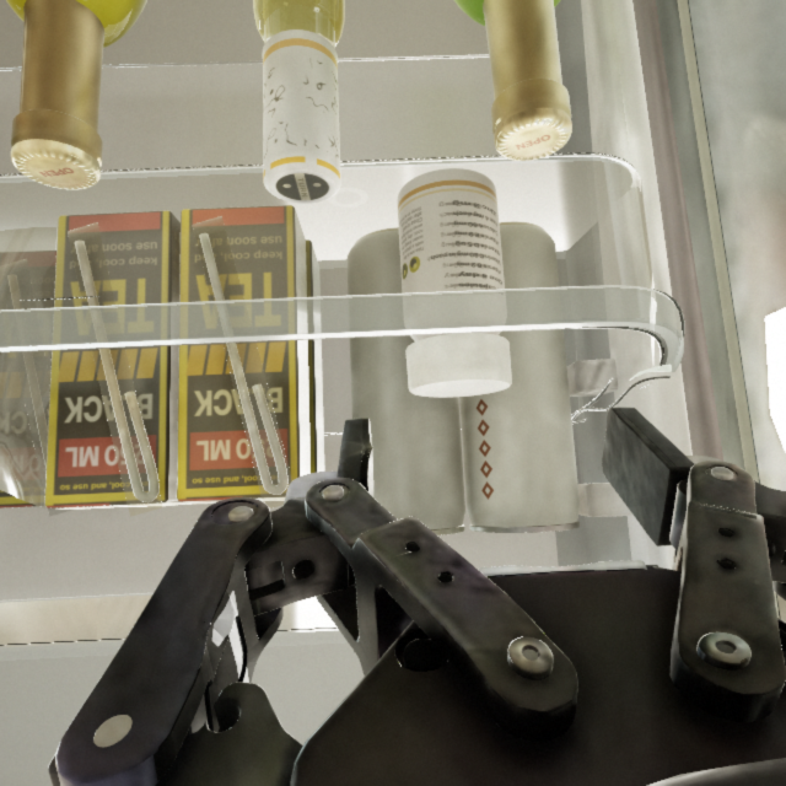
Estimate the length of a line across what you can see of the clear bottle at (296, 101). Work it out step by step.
True size ≈ 2.8 cm
Endpoints: (262, 101), (338, 101)
Size in pixels = 338 − 262 = 76 px
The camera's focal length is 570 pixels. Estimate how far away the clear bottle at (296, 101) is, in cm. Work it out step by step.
Depth = focal length × true size ÷ size in pixels = 570 × 2.8 ÷ 76 = 21.0 cm
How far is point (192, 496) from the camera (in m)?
0.241
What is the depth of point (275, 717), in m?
0.077
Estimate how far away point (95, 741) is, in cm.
6.8
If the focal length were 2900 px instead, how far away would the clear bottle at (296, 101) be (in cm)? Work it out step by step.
Depth = focal length × true size ÷ size in pixels = 2900 × 2.8 ÷ 76 = 106.8 cm
